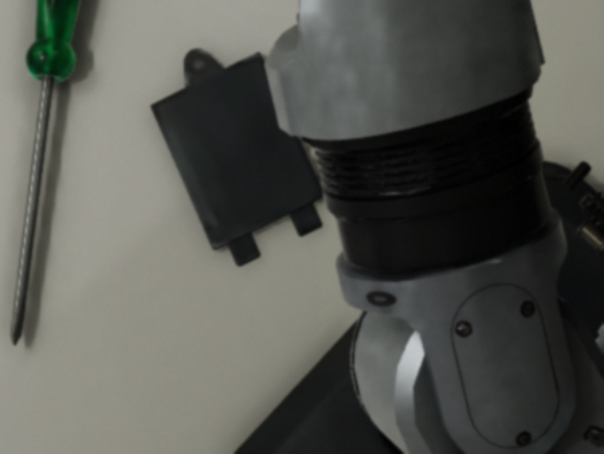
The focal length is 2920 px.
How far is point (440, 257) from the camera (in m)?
0.732
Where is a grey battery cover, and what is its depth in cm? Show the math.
Location: (259, 167)
Edge pixels: (190, 50), (269, 223)
Apparent size = sqrt((269 - 190)**2 + (223 - 50)**2) = 190 px
Real size ~ 7.2 cm
Distance from the camera = focal length * real size / apparent size = 2920 * 7.2 / 190 = 110.7 cm
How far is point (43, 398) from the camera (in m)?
1.042
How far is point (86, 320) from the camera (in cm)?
104.8
